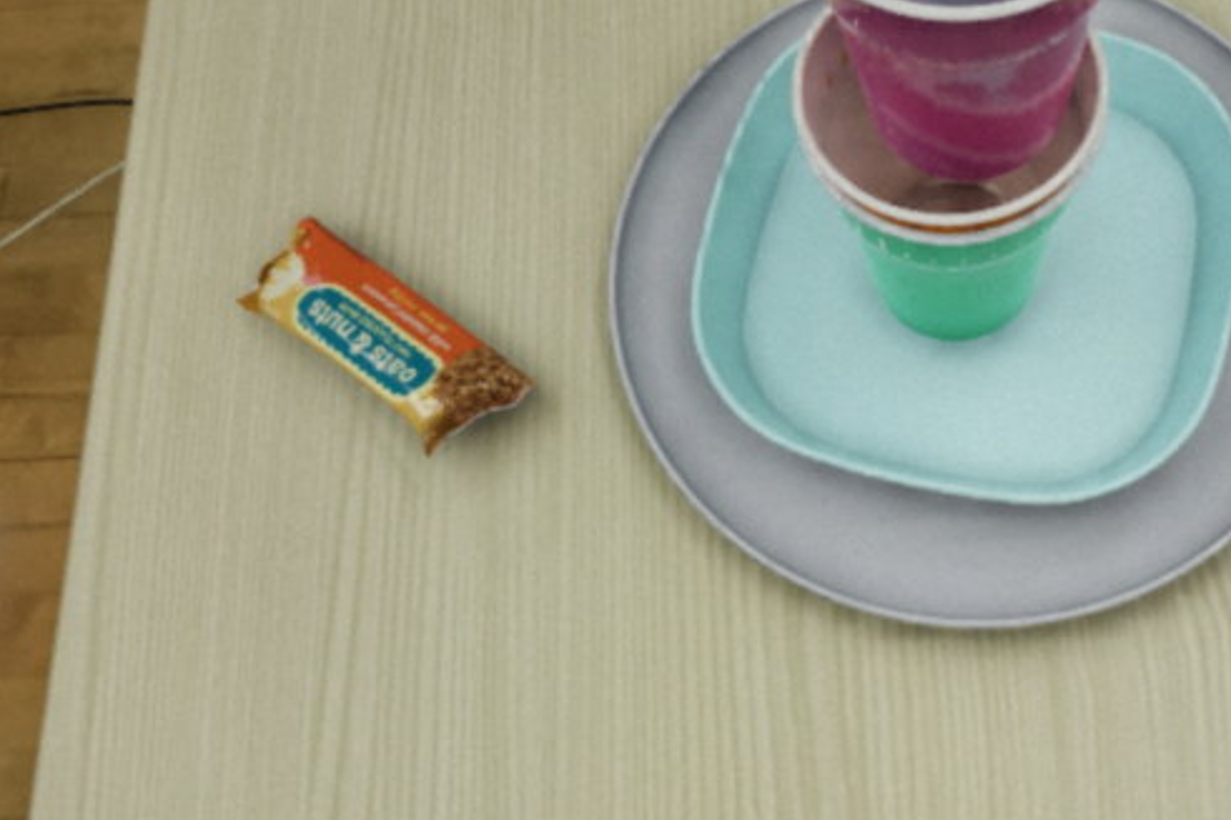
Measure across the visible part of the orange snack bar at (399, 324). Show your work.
Actual size: about 4.1 cm
Opposite edges: (356, 380), (423, 295)
Apparent size = sqrt((423 - 356)^2 + (380 - 295)^2) = 108 px
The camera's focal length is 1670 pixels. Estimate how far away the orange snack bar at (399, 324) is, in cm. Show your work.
Distance = focal length * actual size / apparent size = 1670 * 4.1 / 108 = 63.4 cm
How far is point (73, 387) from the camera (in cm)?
139.7
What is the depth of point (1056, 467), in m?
0.568
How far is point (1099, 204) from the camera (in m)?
0.610
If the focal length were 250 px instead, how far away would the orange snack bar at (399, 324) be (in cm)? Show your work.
Distance = focal length * actual size / apparent size = 250 * 4.1 / 108 = 9.5 cm
